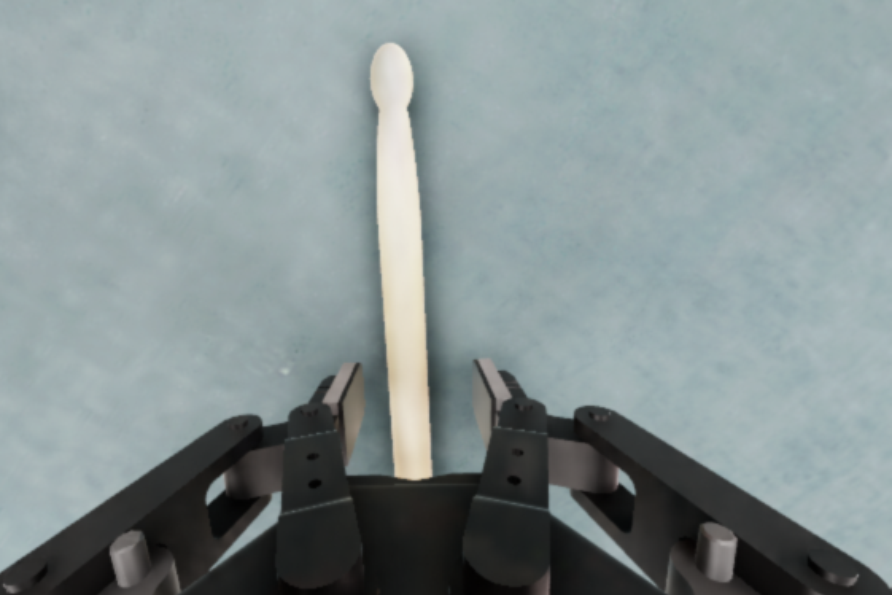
point (730,29) lateral position vs fingertips: 11.0cm to the right
required lateral move for point (61,158): Left
Image vertical correction to aim the jaws at point (730,29): Up
gripper advance to level with point (730,29): 1.8cm
